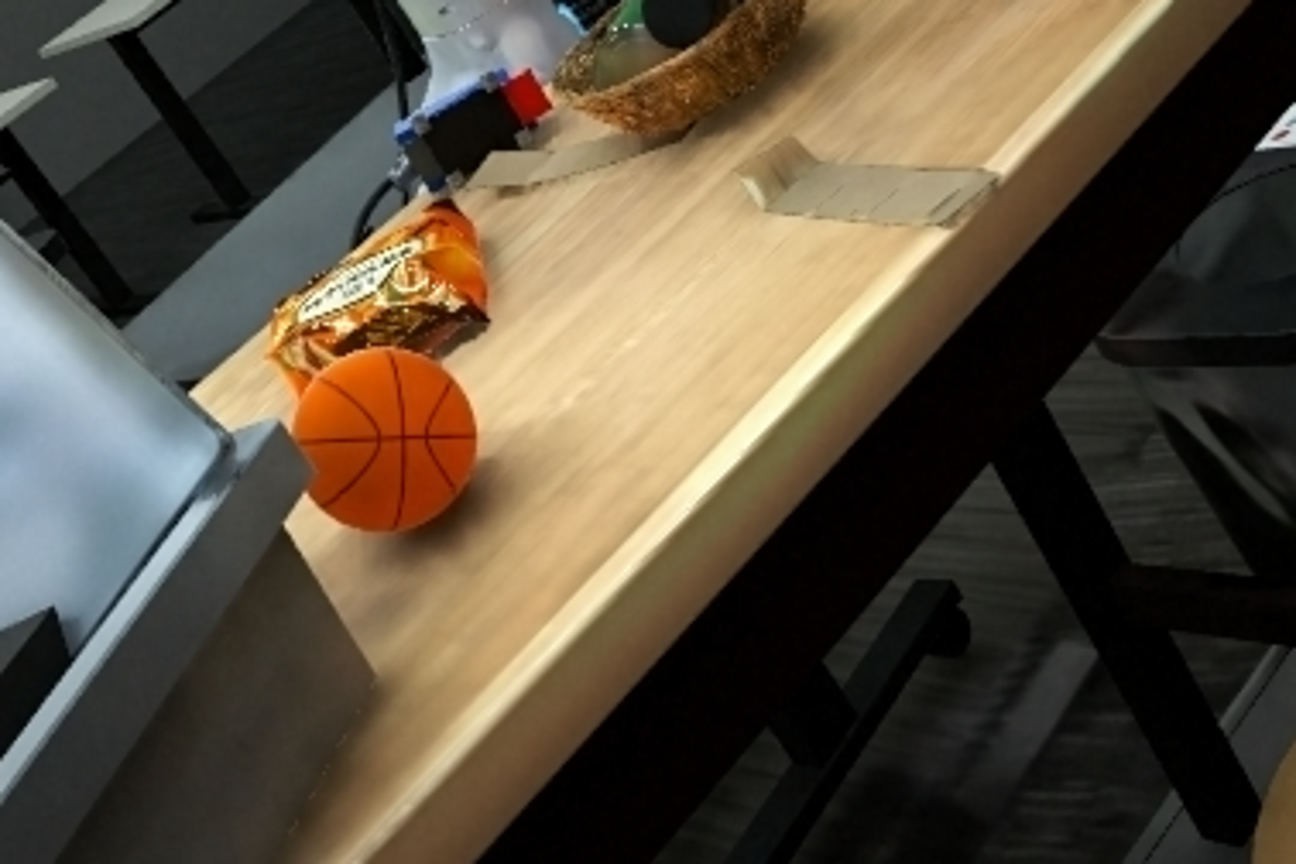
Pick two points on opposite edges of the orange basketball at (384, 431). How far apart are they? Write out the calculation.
Actual size ≈ 8.5 cm
Edges: (384, 346), (384, 530)
Apparent size = 530 − 346 = 184 px
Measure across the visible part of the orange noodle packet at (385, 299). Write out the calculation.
Actual size ≈ 14.0 cm
Edges: (264, 357), (479, 255)
Apparent size = √((479 − 264)² + (357 − 255)²) = 238 px
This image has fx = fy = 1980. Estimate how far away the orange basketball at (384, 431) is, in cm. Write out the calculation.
Distance = focal length × actual size / apparent size = 1980 × 8.5 / 184 = 91.5 cm
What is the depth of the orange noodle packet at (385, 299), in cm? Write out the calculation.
Distance = focal length × actual size / apparent size = 1980 × 14.0 / 238 = 116.5 cm
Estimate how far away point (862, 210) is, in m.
0.97
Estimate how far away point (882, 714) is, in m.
2.24
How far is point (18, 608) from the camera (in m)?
0.78
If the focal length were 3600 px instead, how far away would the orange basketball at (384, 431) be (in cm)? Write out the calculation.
Distance = focal length × actual size / apparent size = 3600 × 8.5 / 184 = 166.3 cm
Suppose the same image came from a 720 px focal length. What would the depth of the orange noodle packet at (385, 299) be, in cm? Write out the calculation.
Distance = focal length × actual size / apparent size = 720 × 14.0 / 238 = 42.4 cm
